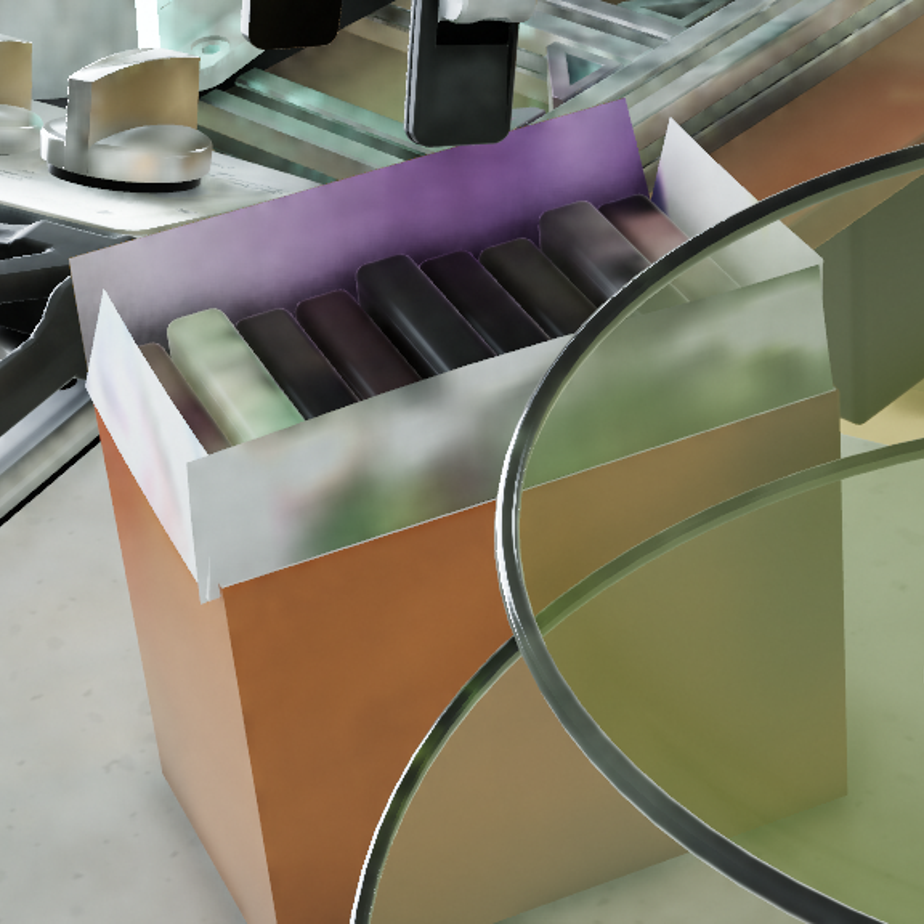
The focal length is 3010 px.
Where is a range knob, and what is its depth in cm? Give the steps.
Position in the image: (127, 135)
Endpoints: (53, 120), (197, 120)
Span in pixels = 197 − 53 = 144 px
Real span ≈ 4.5 cm
Distance = focal length × real span / span in pixels = 3010 × 4.5 / 144 = 94.1 cm
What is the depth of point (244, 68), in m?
1.28
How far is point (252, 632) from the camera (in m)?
0.58
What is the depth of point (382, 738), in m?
0.61
